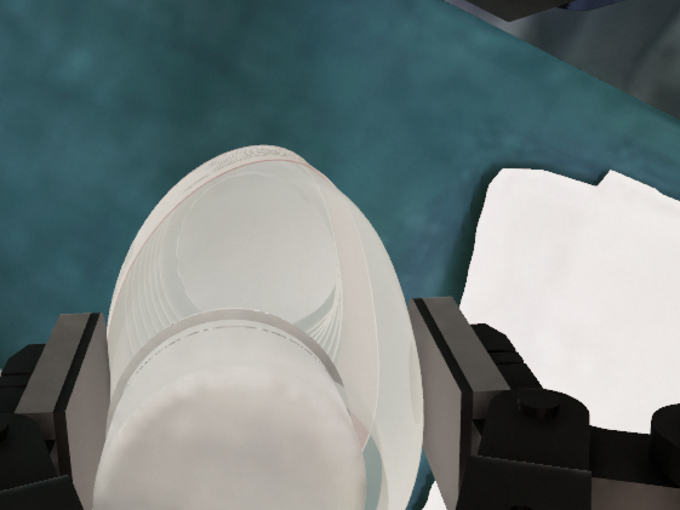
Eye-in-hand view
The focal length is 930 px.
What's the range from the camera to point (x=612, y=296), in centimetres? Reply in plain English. Seen from the camera, point (x=612, y=296) lies at a depth of 36.3 centimetres.
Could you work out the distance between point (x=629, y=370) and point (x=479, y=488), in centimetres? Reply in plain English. Point (x=479, y=488) lies at a distance from point (x=629, y=370) of about 29.2 centimetres.
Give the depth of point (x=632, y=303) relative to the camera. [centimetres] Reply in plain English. The camera is separated from point (x=632, y=303) by 36.4 centimetres.
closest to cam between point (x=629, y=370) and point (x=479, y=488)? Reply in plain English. In the depth comparison of point (x=629, y=370) and point (x=479, y=488), the closer one is point (x=479, y=488).
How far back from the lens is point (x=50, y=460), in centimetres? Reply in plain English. In this image, the depth of point (x=50, y=460) is roughly 10.6 centimetres.
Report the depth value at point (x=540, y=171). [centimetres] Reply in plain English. From the lens, point (x=540, y=171) is about 36.1 centimetres away.
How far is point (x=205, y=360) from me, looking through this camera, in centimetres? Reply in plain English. From where the picture was taken, point (x=205, y=360) is about 10.3 centimetres away.
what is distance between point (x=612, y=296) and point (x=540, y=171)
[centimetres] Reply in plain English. The direct distance between point (x=612, y=296) and point (x=540, y=171) works out to 5.5 centimetres.
